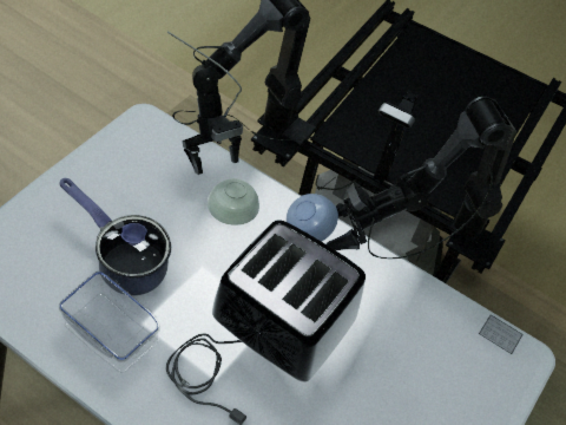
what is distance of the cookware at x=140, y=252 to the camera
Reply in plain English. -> I'd estimate 1.81 m.
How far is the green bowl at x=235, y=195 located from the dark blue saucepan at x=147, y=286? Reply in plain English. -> roughly 0.33 m
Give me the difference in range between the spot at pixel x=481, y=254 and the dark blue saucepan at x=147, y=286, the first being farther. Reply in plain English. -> My estimate is 0.29 m.
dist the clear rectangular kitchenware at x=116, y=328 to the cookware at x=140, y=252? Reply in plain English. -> 0.18 m or so.
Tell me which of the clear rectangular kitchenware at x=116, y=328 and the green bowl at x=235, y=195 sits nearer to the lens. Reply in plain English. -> Going with the clear rectangular kitchenware.
